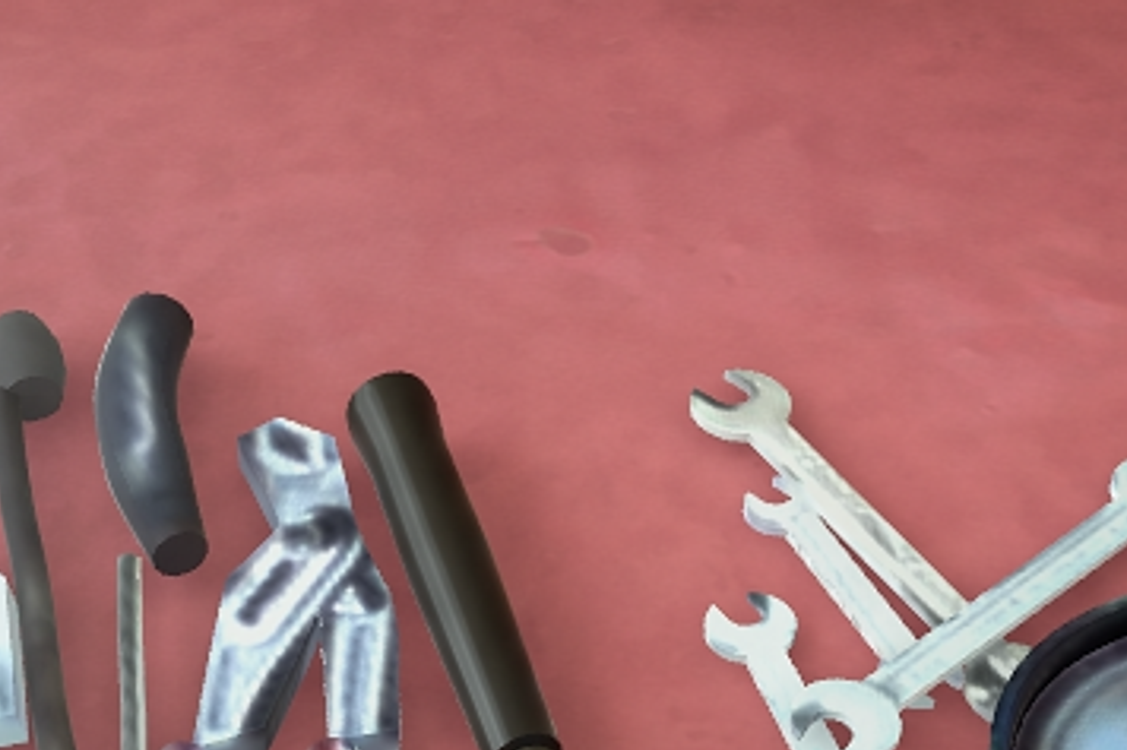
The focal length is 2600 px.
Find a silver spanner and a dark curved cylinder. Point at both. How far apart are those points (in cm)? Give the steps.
Silver spanner: pixel (1100, 536), depth ≈ 68.0 cm
Dark curved cylinder: pixel (134, 375), depth ≈ 73.4 cm
Offset across the image ≈ 25.9 cm
Depth offset = 73.4 - 68.0 = 5.4 cm
Straight-line distance = √(offset across the image² + depth offset²) = √(25.9² + 5.4²) = 26.5 cm
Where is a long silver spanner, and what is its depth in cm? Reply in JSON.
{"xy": [906, 571], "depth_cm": 67.7}
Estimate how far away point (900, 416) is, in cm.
72.9
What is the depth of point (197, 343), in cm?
77.9
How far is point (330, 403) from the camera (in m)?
0.754
